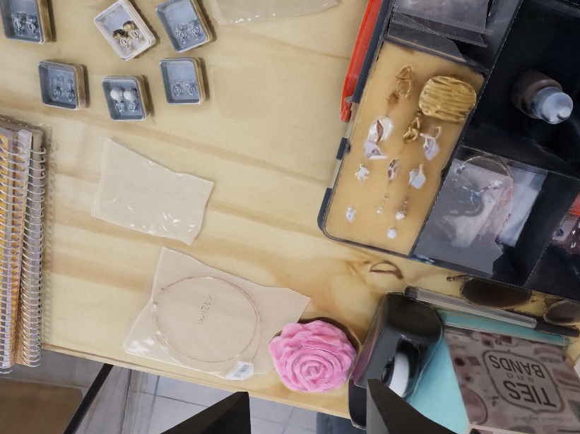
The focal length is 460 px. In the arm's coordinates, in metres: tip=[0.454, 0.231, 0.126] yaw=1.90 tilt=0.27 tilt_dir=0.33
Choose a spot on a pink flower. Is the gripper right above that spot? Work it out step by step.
Pink flower: at (293, 351)
Going straight down, the gripper lands at: (330, 143)
Gap right in the image ≈ -0.031 m
Gap up in the image ≈ -0.158 m
Image right, in the arm's axes = (cos(yaw), sin(yaw)) = (cos(1.90), sin(1.90)) = (-0.323, 0.946)
Image up, in the arm's axes = (-sin(yaw), cos(yaw)) = (-0.946, -0.323)
Move = gap right × image right + gap up × image up = -0.031 × (-0.323, 0.946) + (-0.158) × (-0.946, -0.323) = (0.159, 0.022) m
Goal = tip + move = (0.454, 0.231) + (0.159, 0.022) = (0.613, 0.253) m
Length of the move = √(0.159² + 0.022²) = 0.161 m
Lined up (within 0.02 m)? 0.161 ≥ 0.02, so no
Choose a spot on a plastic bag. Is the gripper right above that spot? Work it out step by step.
Plastic bag: at (128, 181)
Going straight down, the gripper lands at: (330, 143)
Gap right in the image ≈ -0.130 m
Gap up in the image ≈ -0.023 m
Image right, in the arm's axes = (cos(yaw), sin(yaw)) = (cos(1.90), sin(1.90)) = (-0.323, 0.946)
Image up, in the arm's axes = (-sin(yaw), cos(yaw)) = (-0.946, -0.323)
Move = gap right × image right + gap up × image up = -0.130 × (-0.323, 0.946) + (-0.023) × (-0.946, -0.323) = (0.064, -0.116) m
Goal = tip + move = (0.454, 0.231) + (0.064, -0.116) = (0.518, 0.115) m
Length of the move = √(0.064² + (-0.116)²) = 0.132 m
Lined up (within 0.02 m)? 0.132 ≥ 0.02, so no
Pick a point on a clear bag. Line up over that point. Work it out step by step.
Clear bag: at (180, 317)
Going straight down, the gripper lands at: (330, 143)
Gap right in the image ≈ -0.115 m
Gap up in the image ≈ -0.135 m
Image right, in the arm's axes = (cos(yaw), sin(yaw)) = (cos(1.90), sin(1.90)) = (-0.323, 0.946)
Image up, in the arm's axes = (-sin(yaw), cos(yaw)) = (-0.946, -0.323)
Move = gap right × image right + gap up × image up = -0.115 × (-0.323, 0.946) + (-0.135) × (-0.946, -0.323) = (0.165, -0.065) m
Goal = tip + move = (0.454, 0.231) + (0.165, -0.065) = (0.619, 0.166) m
Length of the move = √(0.165² + (-0.065)²) = 0.177 m
Lined up already (within 0.02 m)? 0.177 ≥ 0.02, so no
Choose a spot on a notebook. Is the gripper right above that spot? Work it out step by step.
Notebook: at (28, 320)
Going straight down, the gripper lands at: (330, 143)
Gap right in the image ≈ -0.224 m
Gap up in the image ≈ -0.131 m
Image right, in the arm's axes = (cos(yaw), sin(yaw)) = (cos(1.90), sin(1.90)) = (-0.323, 0.946)
Image up, in the arm's axes = (-sin(yaw), cos(yaw)) = (-0.946, -0.323)
Move = gap right × image right + gap up × image up = -0.224 × (-0.323, 0.946) + (-0.131) × (-0.946, -0.323) = (0.196, -0.170) m
Goal = tip + move = (0.454, 0.231) + (0.196, -0.170) = (0.650, 0.061) m
Length of the move = √(0.196² + (-0.170)²) = 0.259 m
Lined up (within 0.02 m)? 0.259 ≥ 0.02, so no
